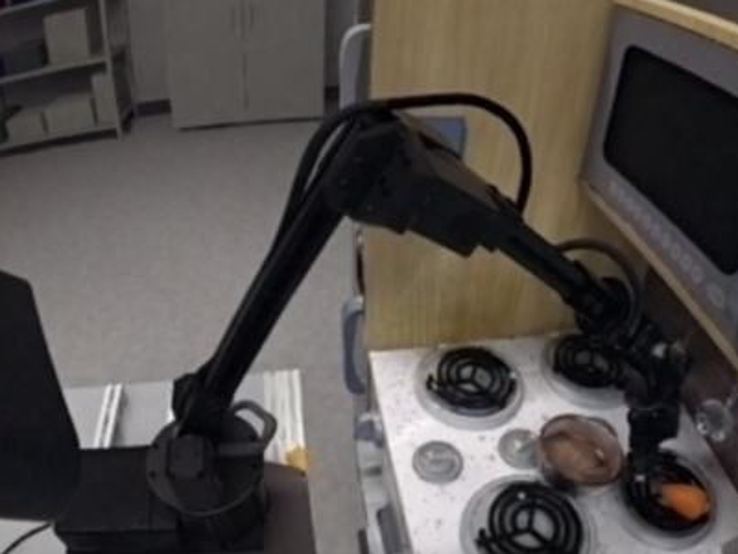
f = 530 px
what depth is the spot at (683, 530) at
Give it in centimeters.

42.6

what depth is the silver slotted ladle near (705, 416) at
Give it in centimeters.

51.5

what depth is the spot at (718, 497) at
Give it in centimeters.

46.8

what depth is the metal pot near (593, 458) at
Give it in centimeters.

51.8

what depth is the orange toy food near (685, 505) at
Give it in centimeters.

42.4

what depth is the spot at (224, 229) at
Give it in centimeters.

207.9

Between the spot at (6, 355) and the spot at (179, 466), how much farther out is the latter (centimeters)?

22.2

